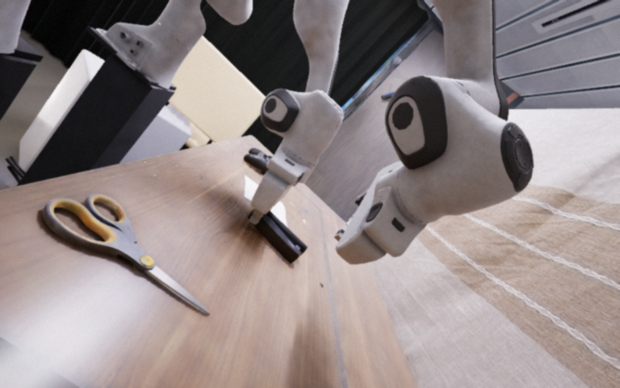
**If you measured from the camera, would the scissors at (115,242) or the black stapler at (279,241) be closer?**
The scissors.

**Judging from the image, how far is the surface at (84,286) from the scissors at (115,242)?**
Approx. 2.2 inches.

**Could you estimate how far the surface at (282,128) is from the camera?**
Approx. 22.3 inches.

